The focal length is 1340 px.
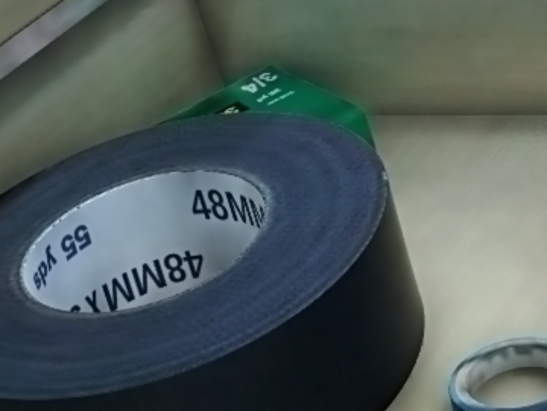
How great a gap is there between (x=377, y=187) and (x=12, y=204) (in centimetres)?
12.9

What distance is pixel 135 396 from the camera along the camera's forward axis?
336 mm

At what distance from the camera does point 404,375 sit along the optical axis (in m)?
0.383

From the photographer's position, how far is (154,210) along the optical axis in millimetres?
440

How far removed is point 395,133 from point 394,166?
2.7cm

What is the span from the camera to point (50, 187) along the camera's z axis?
44.6 cm

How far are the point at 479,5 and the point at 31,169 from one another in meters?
0.173

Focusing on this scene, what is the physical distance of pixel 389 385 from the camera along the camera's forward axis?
376mm

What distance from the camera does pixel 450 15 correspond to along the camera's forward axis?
1.636 ft

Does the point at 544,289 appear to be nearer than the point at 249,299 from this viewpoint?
No

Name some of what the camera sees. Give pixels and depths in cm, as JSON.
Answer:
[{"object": "small blue tape roll", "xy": [488, 361], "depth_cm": 37.3}, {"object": "black tape roll", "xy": [263, 261], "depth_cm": 37.0}]

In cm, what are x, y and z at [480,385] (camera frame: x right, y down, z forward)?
(5.7, 5.0, 37.5)

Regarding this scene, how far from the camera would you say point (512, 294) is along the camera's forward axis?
0.409 meters

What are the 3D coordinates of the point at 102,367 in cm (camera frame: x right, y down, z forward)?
(-4.4, 4.2, 34.5)

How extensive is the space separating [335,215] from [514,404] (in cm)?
7.1

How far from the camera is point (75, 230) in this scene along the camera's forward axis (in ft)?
1.411
